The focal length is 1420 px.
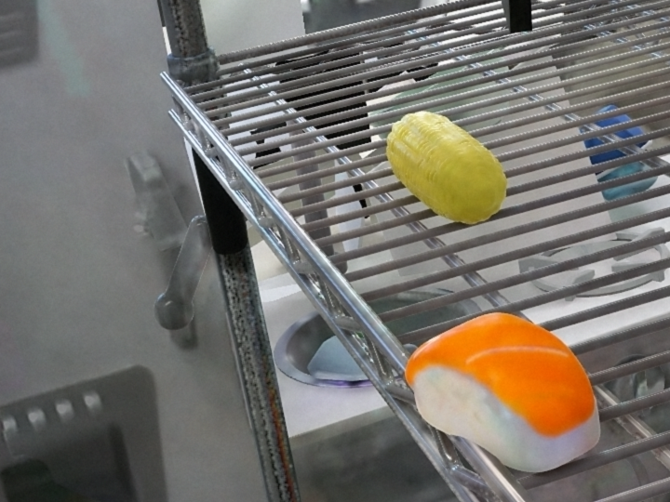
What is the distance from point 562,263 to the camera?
0.486 meters

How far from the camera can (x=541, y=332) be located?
375mm

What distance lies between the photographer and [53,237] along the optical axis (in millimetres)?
888

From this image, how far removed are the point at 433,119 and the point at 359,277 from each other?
9.4 centimetres

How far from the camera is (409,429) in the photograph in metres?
0.441

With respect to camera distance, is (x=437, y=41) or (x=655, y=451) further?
(x=437, y=41)

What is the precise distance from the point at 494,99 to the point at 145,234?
304mm

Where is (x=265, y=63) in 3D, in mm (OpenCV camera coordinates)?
(-40, -109, 831)

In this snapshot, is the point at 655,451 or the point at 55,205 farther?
the point at 55,205

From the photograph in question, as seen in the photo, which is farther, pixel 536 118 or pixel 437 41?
pixel 437 41

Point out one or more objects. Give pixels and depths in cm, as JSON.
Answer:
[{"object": "yellow corn toy", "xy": [451, 158], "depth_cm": 53.0}, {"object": "orange sushi toy", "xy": [522, 393], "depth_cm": 35.9}]

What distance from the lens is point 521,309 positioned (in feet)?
1.518

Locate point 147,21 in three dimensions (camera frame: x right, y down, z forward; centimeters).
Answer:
(-11.2, -13.8, 85.7)

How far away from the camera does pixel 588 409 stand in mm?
364

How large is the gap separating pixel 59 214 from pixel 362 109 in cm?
26.2

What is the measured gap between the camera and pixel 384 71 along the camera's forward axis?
76.6 cm

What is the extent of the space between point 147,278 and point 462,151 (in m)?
0.420

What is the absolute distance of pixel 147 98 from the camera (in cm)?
87.3
